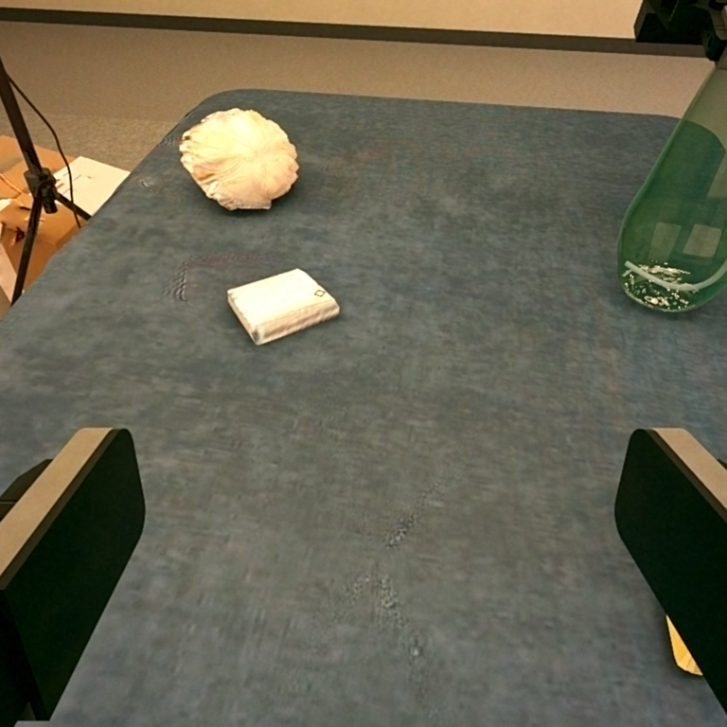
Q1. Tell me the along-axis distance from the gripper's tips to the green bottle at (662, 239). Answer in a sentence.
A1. For the fingertips to be even with the green bottle at (662, 239), the arm must advance 34.2 centimeters.

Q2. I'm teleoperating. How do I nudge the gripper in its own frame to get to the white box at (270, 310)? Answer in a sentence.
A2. The fingertips will meet the white box at (270, 310) after a gripper-frame move of 7.4 centimeters left, 9.2 centimeters down and 34.4 centimeters forward.

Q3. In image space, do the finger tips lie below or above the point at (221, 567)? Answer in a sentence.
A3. In the shot, the finger tips are above the point at (221, 567).

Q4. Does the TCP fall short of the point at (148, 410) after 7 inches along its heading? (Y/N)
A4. Y.

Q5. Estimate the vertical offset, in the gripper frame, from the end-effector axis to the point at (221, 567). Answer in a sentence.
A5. The TCP, moving up or down in gripper coordinates to center on the point at (221, 567), needs to go 18.1 centimeters down.

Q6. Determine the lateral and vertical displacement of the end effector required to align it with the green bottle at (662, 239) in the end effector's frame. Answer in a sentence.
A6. The alignment correction needed for the green bottle at (662, 239) in the tool frame is 22.5 centimeters right and 3.5 centimeters down.

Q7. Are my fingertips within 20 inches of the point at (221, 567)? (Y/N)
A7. Y.

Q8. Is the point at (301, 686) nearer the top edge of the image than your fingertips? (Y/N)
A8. N.

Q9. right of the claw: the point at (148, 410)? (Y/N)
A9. N.

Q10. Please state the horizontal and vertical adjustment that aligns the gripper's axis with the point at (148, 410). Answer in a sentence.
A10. The in-plane displacement from the gripper axis to the point at (148, 410) amounts to 15.3 centimeters left and 14.1 centimeters down.

